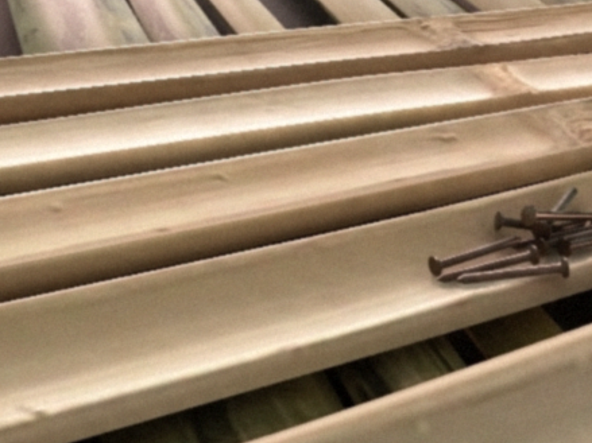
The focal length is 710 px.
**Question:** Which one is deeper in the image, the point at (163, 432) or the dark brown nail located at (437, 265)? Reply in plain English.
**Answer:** That would be the dark brown nail located at (437, 265).

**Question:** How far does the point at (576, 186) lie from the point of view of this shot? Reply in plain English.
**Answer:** The camera is 16.4 centimetres from the point at (576, 186).

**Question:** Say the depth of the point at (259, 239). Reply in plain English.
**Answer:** Looks like 14.7 centimetres.

